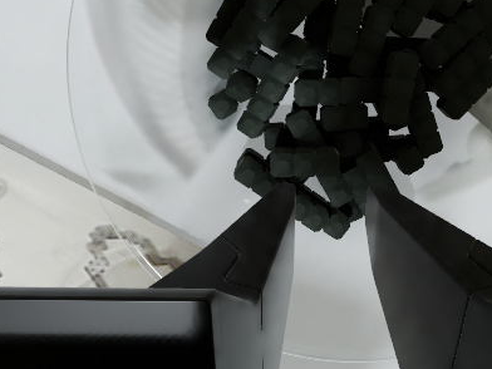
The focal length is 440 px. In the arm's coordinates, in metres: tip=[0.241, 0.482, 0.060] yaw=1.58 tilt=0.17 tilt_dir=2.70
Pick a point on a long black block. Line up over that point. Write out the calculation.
Long black block: pixel (350, 9)
Going straight down, the gripper lands at: (311, 163)
Offset right in the image ≈ 0.012 m
Offset up in the image ≈ 0.049 m
Image right, in the arm's axes = (cos(yaw), sin(yaw)) = (cos(1.58), sin(1.58)) = (-0.009, 1.000)
Image up, in the arm's axes = (-sin(yaw), cos(yaw)) = (-1.000, -0.009)
Move = offset right · image right + offset up · image up = 0.012 · (-0.009, 1.000) + 0.049 · (-1.000, -0.009) = (-0.049, 0.012) m
New position = tip + move = (0.241, 0.482) + (-0.049, 0.012) = (0.192, 0.494) m
Length of the move = √((-0.049)² + 0.012²) = 0.050 m
Lined up before the move (within 0.02 m)? 0.050 ≥ 0.02, so no
